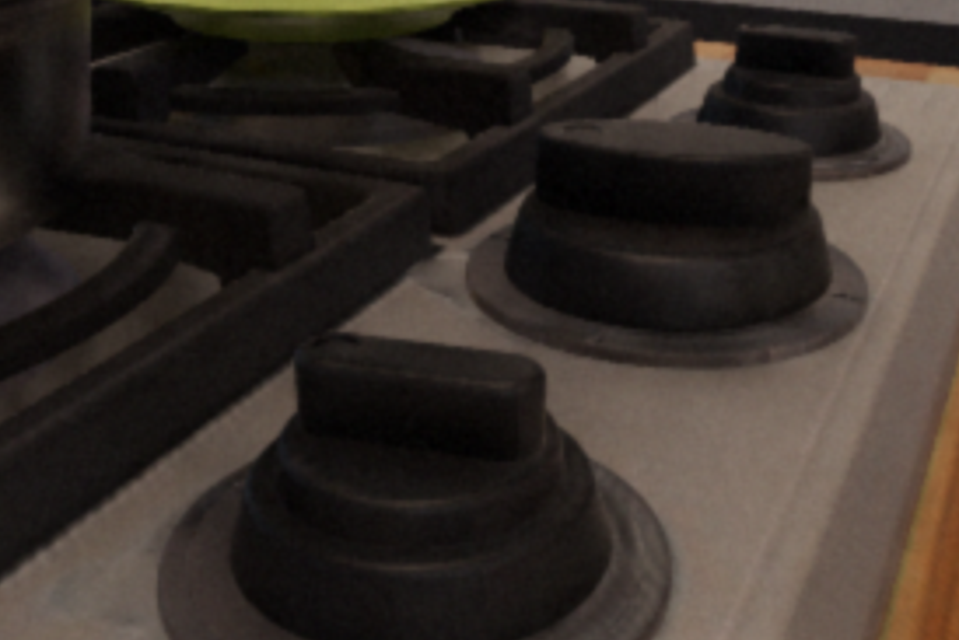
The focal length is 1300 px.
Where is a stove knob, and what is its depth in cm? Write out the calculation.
Position in the image: (428, 498)
Endpoints: (245, 480), (612, 525)
Span in pixels = √((612 - 245)² + (525 - 480)²) = 370 px
Actual span ≈ 3.4 cm
Depth = focal length · actual span / span in pixels = 1300 · 3.4 / 370 = 11.9 cm
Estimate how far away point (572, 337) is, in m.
0.17
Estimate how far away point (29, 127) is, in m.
0.14
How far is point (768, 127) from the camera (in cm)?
24.3
